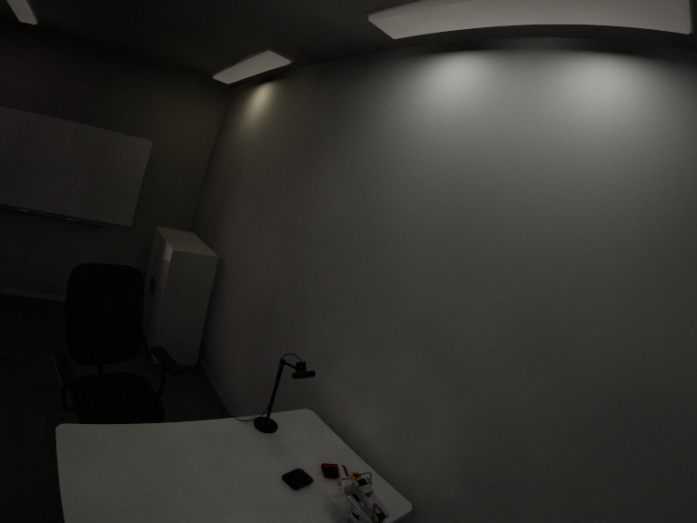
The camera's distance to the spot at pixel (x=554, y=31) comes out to 39.4 in.
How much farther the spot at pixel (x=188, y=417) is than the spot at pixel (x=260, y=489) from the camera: 46.4 in.
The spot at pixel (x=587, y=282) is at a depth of 36.5 in.
